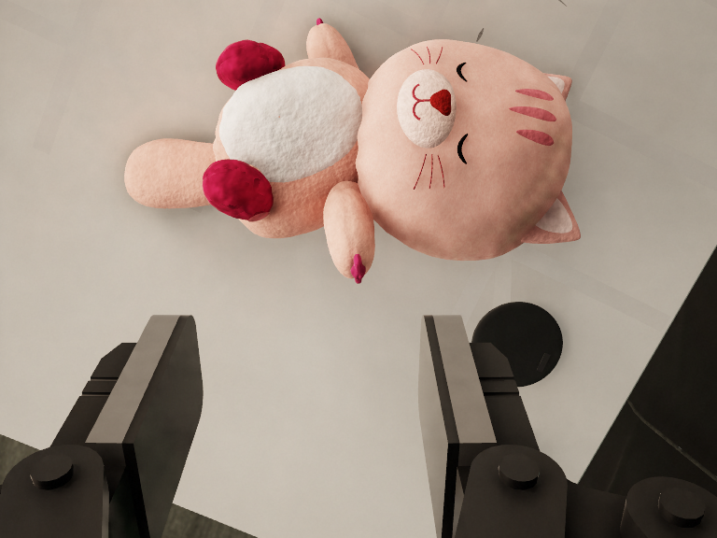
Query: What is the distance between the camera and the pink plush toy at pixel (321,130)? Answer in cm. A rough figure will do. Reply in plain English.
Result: Somewhere near 36 cm.
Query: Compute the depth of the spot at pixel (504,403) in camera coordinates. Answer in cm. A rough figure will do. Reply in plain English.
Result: It's roughly 11 cm from the lens.
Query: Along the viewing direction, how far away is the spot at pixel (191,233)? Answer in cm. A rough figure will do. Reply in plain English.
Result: The camera is 46 cm from the spot at pixel (191,233).
